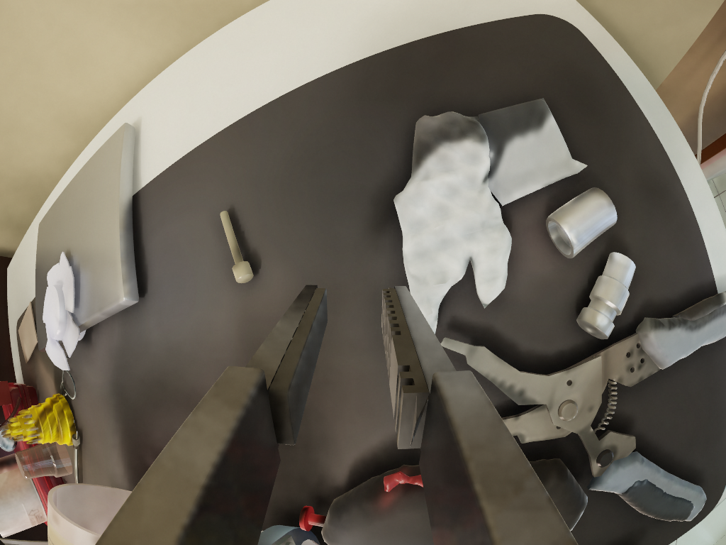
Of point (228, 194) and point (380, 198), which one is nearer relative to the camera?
point (380, 198)

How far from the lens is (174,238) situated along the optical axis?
0.546 feet

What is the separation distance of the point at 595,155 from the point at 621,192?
2.2cm

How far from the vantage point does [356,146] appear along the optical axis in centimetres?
14.3

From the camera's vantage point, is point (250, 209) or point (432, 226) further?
point (250, 209)

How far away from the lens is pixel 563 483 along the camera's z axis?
0.279 feet

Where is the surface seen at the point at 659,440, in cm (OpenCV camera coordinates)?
(15.1, 8.5, 9.1)

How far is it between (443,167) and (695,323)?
0.141 metres

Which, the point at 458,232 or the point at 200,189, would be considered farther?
the point at 200,189

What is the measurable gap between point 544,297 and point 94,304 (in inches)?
10.46

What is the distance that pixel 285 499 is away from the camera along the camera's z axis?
134 mm

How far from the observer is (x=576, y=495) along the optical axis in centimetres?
8.2

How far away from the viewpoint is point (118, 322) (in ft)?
0.574

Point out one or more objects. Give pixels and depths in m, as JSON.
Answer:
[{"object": "white impeller", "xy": [64, 292], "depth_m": 0.167}, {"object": "silver metal cylinder", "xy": [578, 226], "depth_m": 0.099}, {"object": "grey handled wire stripper", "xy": [671, 343], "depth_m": 0.086}, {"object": "yellow ribbed cone", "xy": [59, 419], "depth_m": 0.172}, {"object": "crumpled white tissue", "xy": [455, 183], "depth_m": 0.119}]

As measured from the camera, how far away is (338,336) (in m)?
0.136

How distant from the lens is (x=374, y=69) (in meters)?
0.146

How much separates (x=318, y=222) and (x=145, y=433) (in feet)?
0.621

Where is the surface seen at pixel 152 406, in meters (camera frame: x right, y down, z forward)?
(-0.139, 0.089, 0.161)
